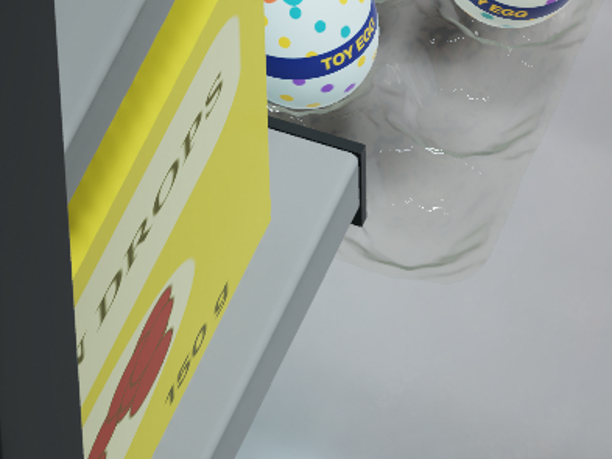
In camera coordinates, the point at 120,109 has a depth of 1.70 m.
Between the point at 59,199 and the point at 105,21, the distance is 0.10 m.
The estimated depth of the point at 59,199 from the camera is 1.53 m.
